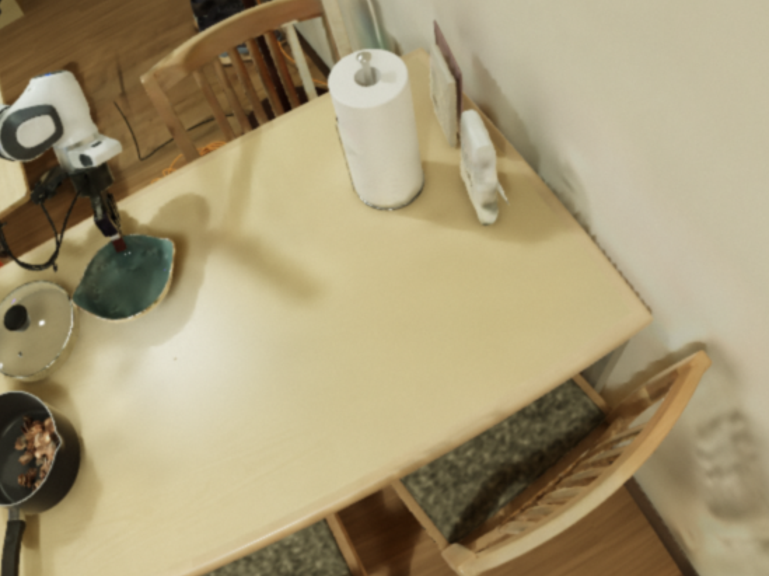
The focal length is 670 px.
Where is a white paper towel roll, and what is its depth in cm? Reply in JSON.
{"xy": [366, 139], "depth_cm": 103.5}
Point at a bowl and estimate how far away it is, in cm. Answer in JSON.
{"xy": [150, 275], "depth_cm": 119.9}
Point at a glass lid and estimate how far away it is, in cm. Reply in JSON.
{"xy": [41, 318], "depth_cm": 118.3}
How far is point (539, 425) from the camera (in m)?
1.251
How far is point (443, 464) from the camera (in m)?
1.255
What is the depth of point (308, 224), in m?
1.224
